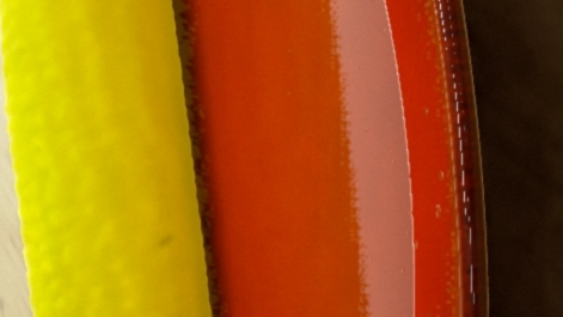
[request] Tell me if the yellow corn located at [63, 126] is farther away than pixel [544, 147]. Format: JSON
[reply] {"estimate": true}
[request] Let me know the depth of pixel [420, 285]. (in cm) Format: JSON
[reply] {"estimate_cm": 18.6}
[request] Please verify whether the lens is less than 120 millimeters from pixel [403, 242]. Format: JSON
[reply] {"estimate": false}
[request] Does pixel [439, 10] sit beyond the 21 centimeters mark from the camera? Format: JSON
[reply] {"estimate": false}
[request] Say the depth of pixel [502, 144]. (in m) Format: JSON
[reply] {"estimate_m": 0.230}
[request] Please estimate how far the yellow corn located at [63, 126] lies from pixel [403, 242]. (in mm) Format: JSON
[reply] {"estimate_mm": 109}
